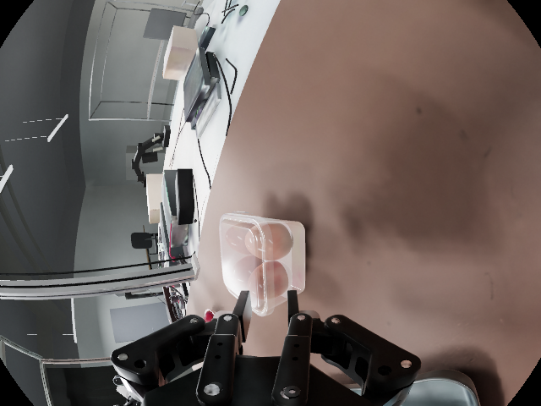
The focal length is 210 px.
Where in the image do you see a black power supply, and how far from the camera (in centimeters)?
(184, 213), 54.3 centimeters

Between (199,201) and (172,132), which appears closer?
(199,201)

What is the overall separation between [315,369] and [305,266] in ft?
0.502

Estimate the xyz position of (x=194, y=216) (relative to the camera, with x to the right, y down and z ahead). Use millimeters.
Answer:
(-207, 38, 561)

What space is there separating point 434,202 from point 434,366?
5.15 inches

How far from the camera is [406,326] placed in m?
0.125

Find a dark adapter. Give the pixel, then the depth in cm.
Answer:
(202, 41), 46.1 cm

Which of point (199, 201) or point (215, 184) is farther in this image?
point (199, 201)

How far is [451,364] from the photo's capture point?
3.37 inches

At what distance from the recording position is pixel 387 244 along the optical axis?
0.144 m

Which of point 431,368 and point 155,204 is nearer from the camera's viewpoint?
point 431,368

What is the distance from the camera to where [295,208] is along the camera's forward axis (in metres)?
0.229

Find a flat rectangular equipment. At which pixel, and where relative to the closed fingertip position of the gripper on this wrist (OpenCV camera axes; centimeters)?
(199,98), offset (-15.1, -30.1, 25.7)

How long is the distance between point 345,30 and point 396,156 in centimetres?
13.4

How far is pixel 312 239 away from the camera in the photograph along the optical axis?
210 millimetres

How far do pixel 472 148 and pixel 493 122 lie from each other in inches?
0.93

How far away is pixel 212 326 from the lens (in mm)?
106

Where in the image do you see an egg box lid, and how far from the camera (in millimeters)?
[246,241], 191 millimeters

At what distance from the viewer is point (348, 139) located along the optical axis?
0.168m

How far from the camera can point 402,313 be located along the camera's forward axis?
12.9 cm

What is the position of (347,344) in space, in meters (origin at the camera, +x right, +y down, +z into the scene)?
(0.042, 0.077, 0.094)
